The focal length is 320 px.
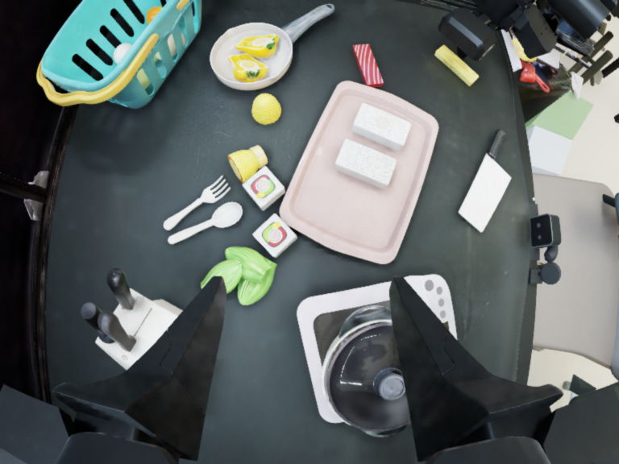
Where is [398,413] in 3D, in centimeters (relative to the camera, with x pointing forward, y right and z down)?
(26.0, 8.5, 17.4)

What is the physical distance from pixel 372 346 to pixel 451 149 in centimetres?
29.1

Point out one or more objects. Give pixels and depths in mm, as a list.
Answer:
- teal basket (58, 53): 297 mm
- husk leaf (247, 296): 360 mm
- white utensil (235, 212): 378 mm

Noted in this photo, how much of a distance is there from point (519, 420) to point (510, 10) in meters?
0.399

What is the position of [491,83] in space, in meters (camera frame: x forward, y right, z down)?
(0.418, 0.297, -0.243)

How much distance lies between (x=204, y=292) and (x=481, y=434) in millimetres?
105

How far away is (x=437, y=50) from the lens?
0.412m

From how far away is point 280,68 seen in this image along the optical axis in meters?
0.407

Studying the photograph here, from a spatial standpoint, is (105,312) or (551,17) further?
(551,17)

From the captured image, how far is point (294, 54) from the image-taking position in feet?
1.364

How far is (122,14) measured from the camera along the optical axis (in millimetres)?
363

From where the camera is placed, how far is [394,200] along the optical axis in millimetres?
386

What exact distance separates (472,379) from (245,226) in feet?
1.092

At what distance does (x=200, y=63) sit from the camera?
413mm

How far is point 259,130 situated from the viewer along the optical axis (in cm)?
39.8

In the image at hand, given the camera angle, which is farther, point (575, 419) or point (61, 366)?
point (61, 366)

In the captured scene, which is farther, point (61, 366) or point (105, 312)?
point (61, 366)

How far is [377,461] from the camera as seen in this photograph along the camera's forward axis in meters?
0.342
